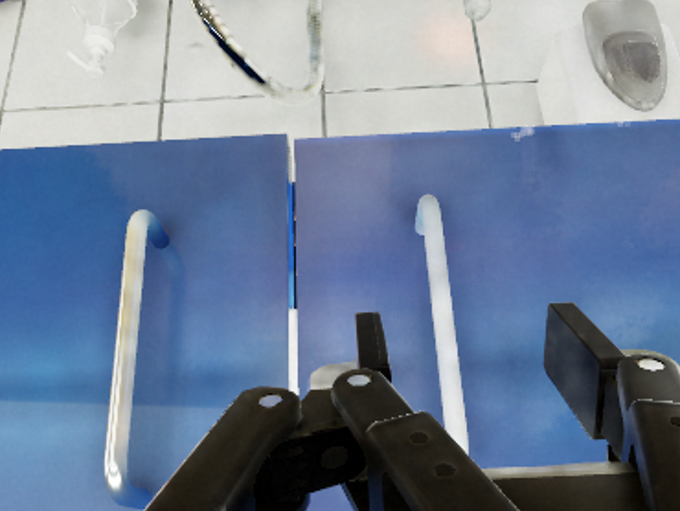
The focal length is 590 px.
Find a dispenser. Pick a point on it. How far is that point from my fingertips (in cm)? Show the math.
Where the fingertips would meet: pixel (461, 336), depth ≈ 17.3 cm
Dispenser: pixel (620, 46), depth ≈ 61.9 cm
Ahead = object depth − fingertip depth = 61.9 − 17.3 = 44.6 cm
Right of the fingertips ≈ 24.8 cm
Down from the fingertips ≈ -28.7 cm
Total distance = √(ahead² + right² + down²) = √(44.6² + 24.8² + (-28.7)²) = 58.5 cm
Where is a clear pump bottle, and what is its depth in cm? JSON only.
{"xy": [96, 6], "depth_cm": 68.2}
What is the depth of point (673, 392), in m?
0.11
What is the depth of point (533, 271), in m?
0.24
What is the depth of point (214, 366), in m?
0.22
